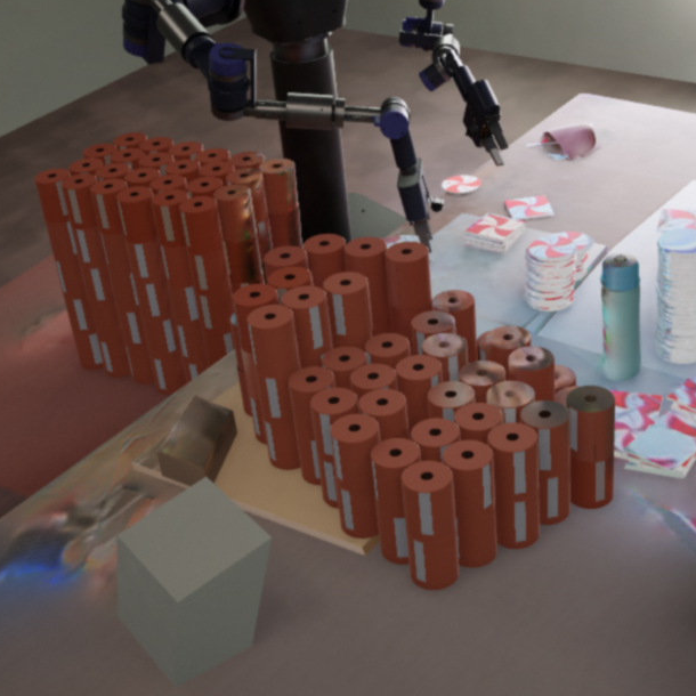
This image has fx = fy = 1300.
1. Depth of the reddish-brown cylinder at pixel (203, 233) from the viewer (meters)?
2.72 meters
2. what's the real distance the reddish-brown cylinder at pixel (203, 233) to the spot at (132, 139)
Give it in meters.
0.48 meters
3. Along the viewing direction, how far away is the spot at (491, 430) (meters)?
2.07 meters
